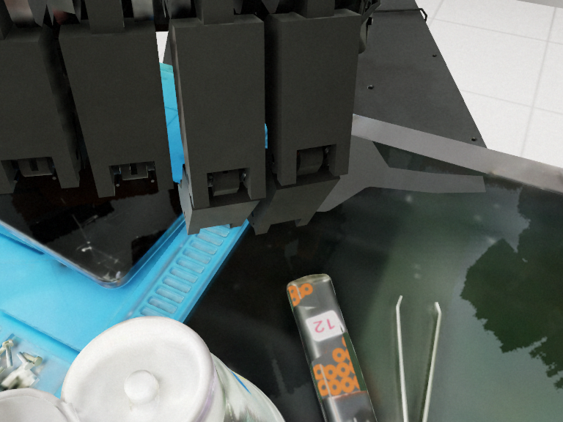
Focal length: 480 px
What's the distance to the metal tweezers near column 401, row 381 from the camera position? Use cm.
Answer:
21.0 centimeters
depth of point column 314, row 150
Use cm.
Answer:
16.8 centimeters
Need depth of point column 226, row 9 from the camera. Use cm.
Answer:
13.2 centimeters
